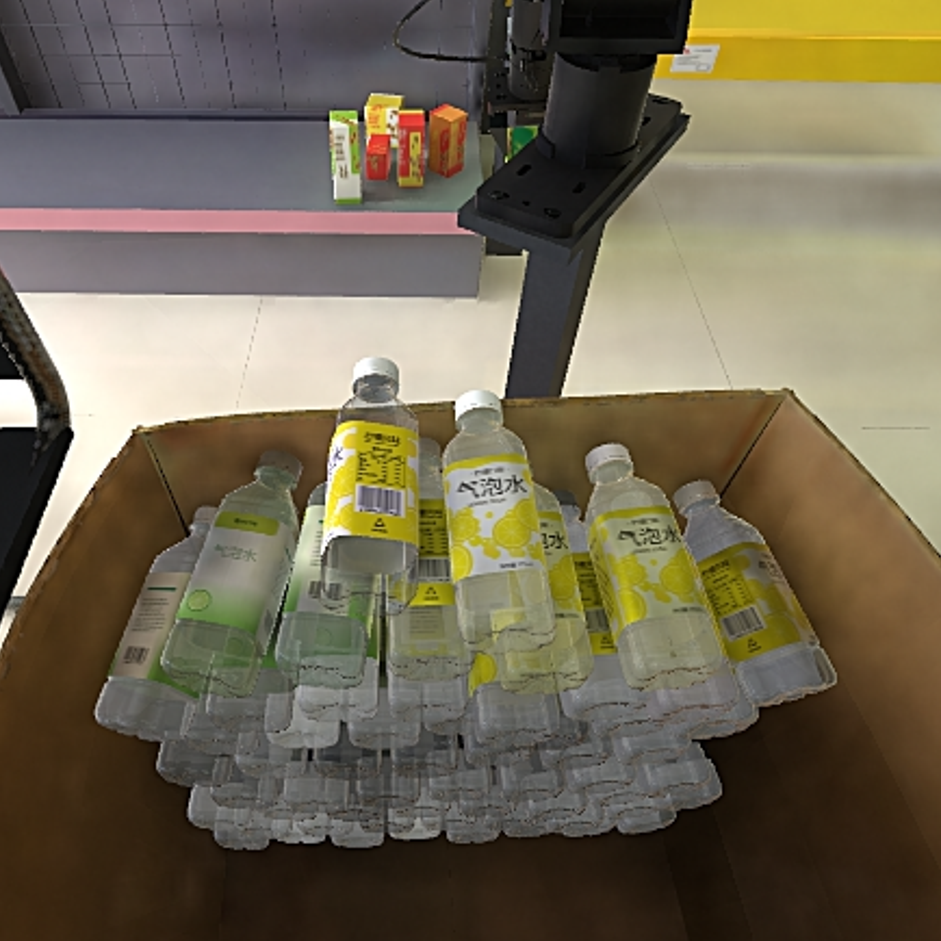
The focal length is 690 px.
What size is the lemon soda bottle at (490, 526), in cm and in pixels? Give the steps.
Real size ≈ 16.7 cm
Edge pixels: (470, 392), (510, 650)
Size in pixels = √((510 - 470)² + (650 - 392)²) = 261 px
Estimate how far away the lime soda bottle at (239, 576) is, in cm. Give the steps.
Real size ≈ 16.9 cm
Edge pixels: (201, 691), (281, 451)
Size in pixels = √((281 - 201)² + (691 - 451)²) = 253 px
Distance = focal length × real size / size in pixels = 690 × 16.9 / 253 = 46.1 cm
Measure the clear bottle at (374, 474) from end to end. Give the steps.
Real size ≈ 15.7 cm
Edge pixels: (366, 615), (381, 375)
Size in pixels = √((381 - 366)² + (615 - 375)²) = 240 px
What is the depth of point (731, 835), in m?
0.60
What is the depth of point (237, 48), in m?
1.30
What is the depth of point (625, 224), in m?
1.42
